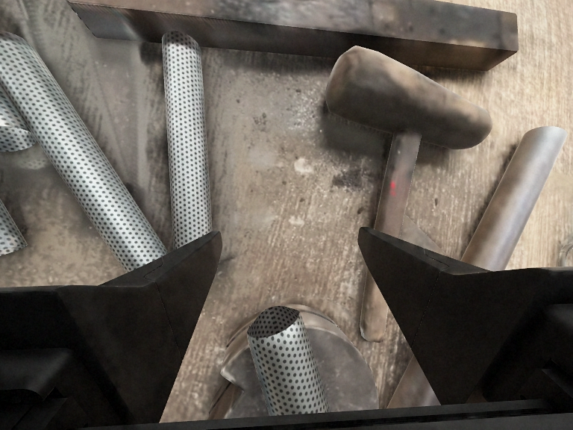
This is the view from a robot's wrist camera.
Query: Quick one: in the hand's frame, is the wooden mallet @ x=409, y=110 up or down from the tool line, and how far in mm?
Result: Move 77 millimetres up.
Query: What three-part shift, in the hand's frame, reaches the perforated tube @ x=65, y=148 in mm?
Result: Move the gripper 208 millimetres left, 40 millimetres up and 109 millimetres forward.
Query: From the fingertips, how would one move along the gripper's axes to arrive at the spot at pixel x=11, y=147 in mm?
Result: Move the gripper 289 millimetres left, 39 millimetres up and 137 millimetres forward.
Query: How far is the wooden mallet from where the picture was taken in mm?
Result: Looks like 232 millimetres.
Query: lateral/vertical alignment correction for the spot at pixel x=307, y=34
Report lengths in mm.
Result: Adjust 33 millimetres right and 165 millimetres up.
